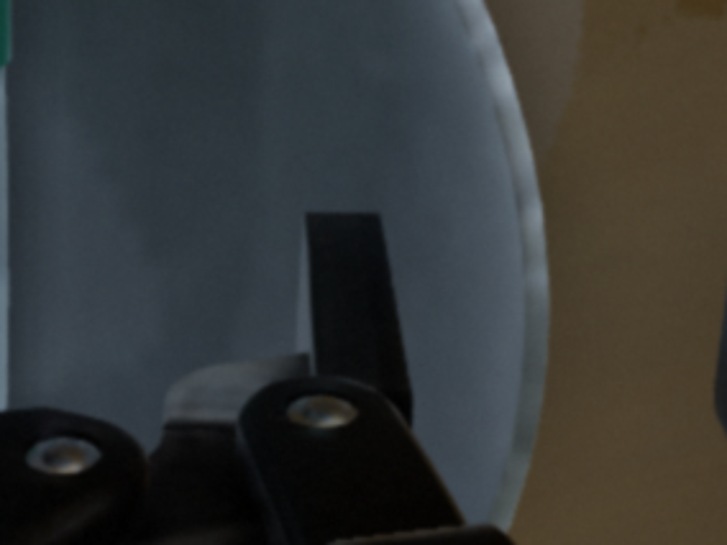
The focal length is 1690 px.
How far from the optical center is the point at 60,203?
259mm

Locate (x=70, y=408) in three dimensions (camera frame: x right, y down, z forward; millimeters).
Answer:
(-47, 22, 270)

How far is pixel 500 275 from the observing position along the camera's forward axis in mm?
203

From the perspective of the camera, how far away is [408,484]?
0.113 meters

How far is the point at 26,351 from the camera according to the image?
0.270m

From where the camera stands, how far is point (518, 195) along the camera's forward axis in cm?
17.5

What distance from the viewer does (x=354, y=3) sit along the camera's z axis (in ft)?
0.752

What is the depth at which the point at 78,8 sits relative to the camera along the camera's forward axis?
246 millimetres

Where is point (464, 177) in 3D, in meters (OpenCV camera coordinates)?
(0.013, -0.012, 0.217)

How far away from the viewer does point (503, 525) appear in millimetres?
192

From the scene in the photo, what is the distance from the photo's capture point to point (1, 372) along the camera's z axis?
9.48 inches

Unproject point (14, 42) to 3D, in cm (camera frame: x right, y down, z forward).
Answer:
(-5.2, -3.5, 24.9)
